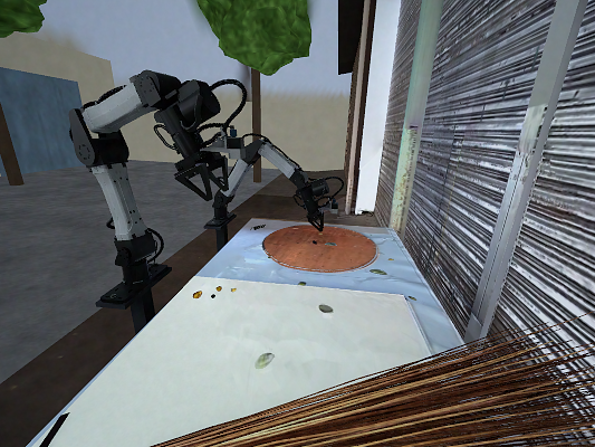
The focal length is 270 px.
lens-to-pale green pole seen at (419,72) distance: 118.6 cm
farther from camera (the spot at pixel (172,102) vs the round copper-orange disk seen at (341,256)): the round copper-orange disk seen at (341,256)
the spot at pixel (239,343) z-depth: 61.4 cm
the round copper-orange disk seen at (341,256)–the pale green pole seen at (419,72) distance: 88.8 cm
d(the spot at pixel (172,102), the spot at pixel (287,254)): 63.6 cm
farther from viewpoint the spot at pixel (63,430) vs the spot at pixel (226,315): the spot at pixel (226,315)
